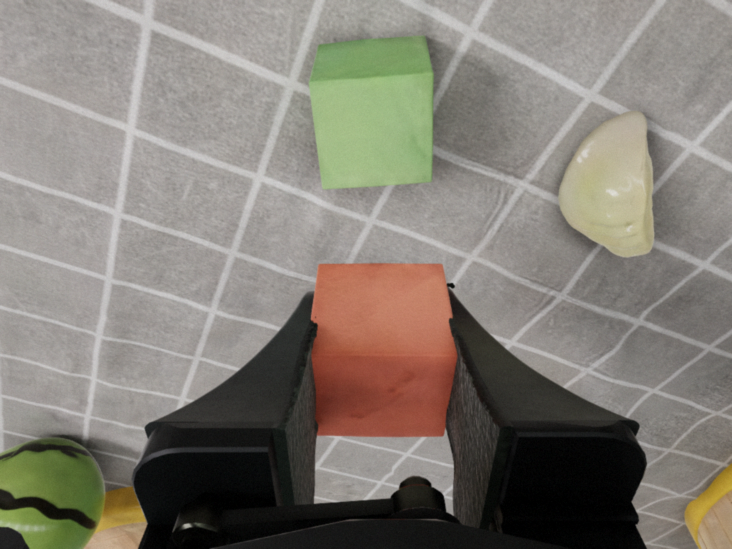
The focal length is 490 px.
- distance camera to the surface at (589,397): 28 cm
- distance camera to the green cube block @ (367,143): 15 cm
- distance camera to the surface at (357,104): 14 cm
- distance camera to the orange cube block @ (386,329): 12 cm
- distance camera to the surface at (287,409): 8 cm
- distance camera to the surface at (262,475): 8 cm
